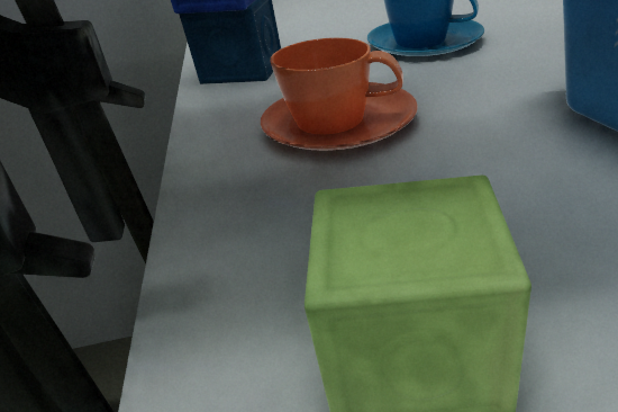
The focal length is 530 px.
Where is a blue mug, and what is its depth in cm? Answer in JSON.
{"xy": [407, 0], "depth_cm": 40.1}
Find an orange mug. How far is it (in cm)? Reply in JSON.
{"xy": [311, 73], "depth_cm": 28.6}
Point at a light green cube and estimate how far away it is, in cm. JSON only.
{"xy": [399, 334], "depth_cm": 13.5}
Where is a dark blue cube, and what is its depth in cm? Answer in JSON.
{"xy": [217, 37], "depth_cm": 38.9}
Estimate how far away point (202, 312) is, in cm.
20.8
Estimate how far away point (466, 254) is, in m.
0.137
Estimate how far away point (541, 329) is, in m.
0.187
